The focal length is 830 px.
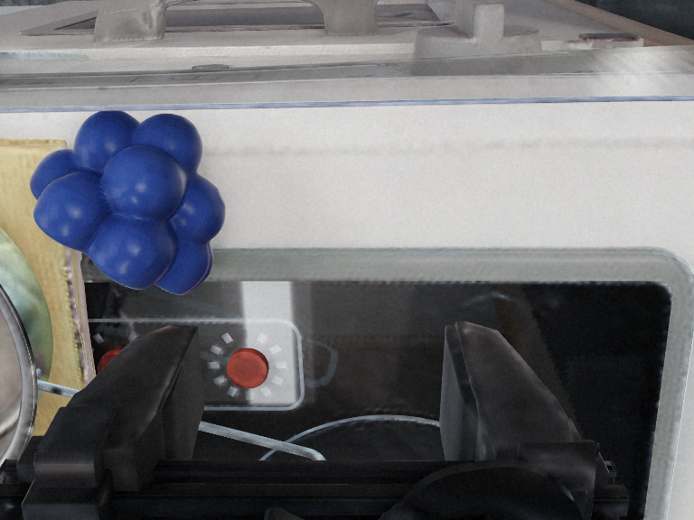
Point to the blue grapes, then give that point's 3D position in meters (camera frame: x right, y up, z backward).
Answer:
(91, 203), at (-0.055, 0.012, -0.178)

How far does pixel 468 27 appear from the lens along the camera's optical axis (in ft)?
0.821

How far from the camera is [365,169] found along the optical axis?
0.712ft

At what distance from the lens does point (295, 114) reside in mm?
212

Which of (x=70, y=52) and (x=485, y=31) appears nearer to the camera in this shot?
(x=485, y=31)

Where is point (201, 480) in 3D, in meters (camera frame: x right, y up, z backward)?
(-0.024, -0.036, -0.136)

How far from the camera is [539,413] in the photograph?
135 millimetres

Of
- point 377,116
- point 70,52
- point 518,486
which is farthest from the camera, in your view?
point 70,52

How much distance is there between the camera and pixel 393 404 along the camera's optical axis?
0.238 meters

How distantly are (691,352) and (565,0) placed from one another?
0.371 m

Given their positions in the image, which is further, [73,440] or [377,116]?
[377,116]

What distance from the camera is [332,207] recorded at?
0.221m

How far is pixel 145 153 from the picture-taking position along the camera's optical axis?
0.181 metres

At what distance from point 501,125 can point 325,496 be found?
11.5cm

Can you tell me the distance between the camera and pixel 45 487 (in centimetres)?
12.3

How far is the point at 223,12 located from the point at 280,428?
34.5cm

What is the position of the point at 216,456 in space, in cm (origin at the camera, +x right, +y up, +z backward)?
(-3.9, -5.9, -24.6)

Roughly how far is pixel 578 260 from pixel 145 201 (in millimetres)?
114
